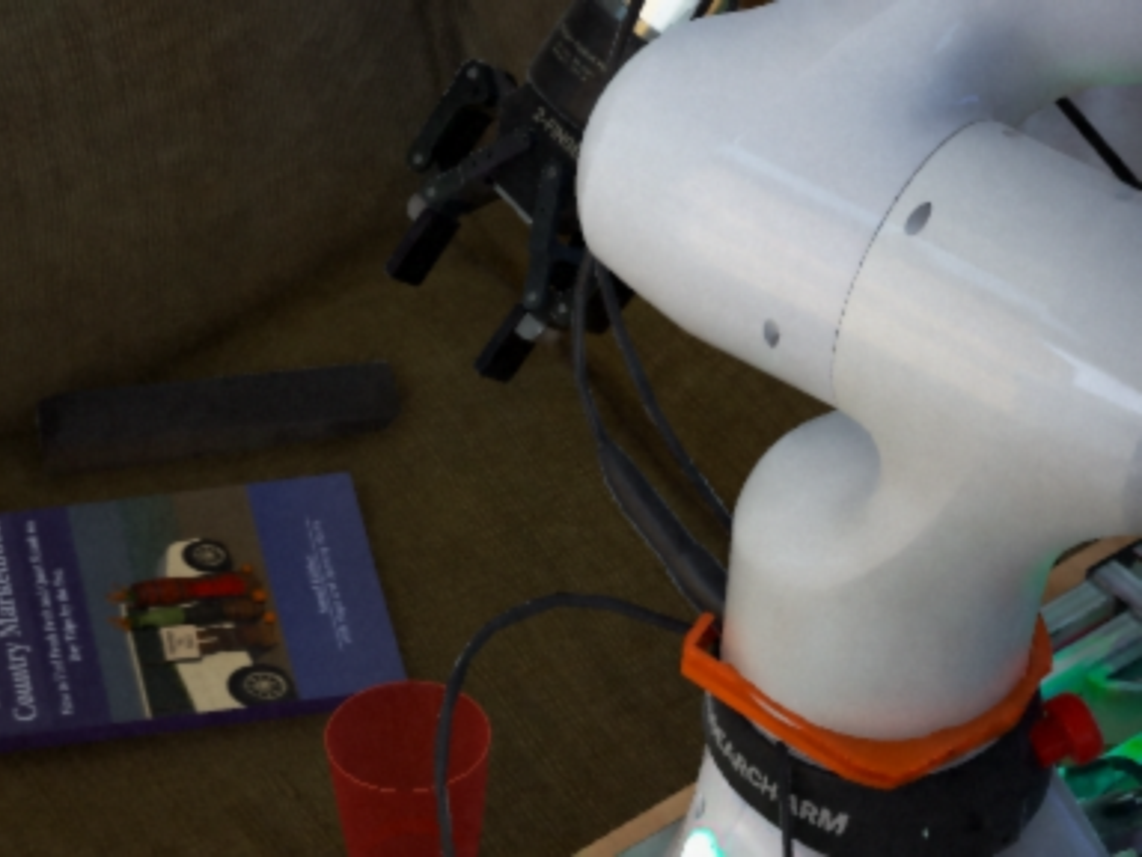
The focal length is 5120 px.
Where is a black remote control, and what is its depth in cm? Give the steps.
Pixel: (239, 412)
Endpoints: (38, 438), (395, 387)
Apparent span = √((395 - 38)² + (438 - 387)²) = 361 px
True span ≈ 18.3 cm
Distance from the camera = focal length × true span / apparent span = 5120 × 18.3 / 361 = 259.5 cm
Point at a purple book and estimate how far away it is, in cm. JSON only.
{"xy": [102, 578], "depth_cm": 249.8}
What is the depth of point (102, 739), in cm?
242.8
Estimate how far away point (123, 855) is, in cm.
237.4
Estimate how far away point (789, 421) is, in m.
2.575
